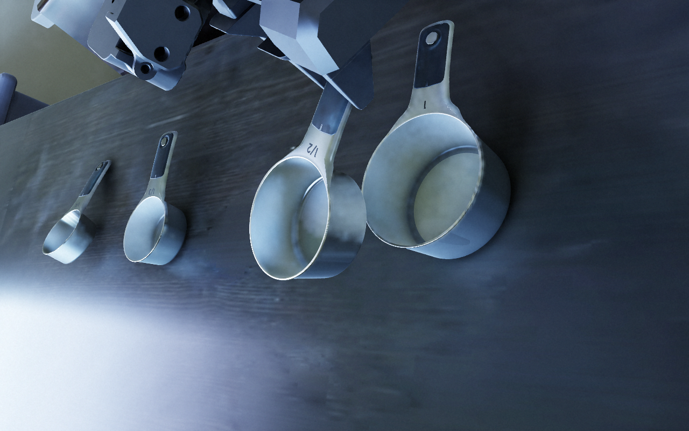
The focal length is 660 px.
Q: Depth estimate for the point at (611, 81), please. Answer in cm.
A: 38.5
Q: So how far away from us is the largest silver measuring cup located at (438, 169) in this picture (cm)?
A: 44.7
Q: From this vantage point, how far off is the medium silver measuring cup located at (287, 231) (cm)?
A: 42.5
